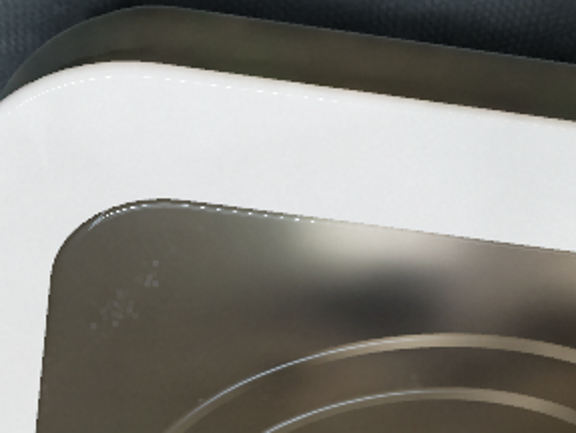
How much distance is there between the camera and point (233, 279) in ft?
0.572

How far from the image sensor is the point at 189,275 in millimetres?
174

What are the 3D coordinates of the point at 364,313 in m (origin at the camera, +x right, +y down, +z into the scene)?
(0.009, 0.012, 0.179)

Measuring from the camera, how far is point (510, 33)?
19.4cm

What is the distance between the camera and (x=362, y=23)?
0.631 ft

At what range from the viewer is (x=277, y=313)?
0.585 feet

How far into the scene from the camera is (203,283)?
0.573ft

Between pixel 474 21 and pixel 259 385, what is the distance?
0.056 metres

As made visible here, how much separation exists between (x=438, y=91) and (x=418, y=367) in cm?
3.9

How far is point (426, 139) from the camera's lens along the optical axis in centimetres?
16.2

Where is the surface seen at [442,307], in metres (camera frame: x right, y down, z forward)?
(0.019, 0.011, 0.179)

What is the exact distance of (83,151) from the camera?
0.161m

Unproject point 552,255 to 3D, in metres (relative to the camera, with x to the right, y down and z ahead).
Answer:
(0.031, 0.005, 0.174)

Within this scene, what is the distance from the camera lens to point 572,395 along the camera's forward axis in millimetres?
190

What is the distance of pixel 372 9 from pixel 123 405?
0.062 m
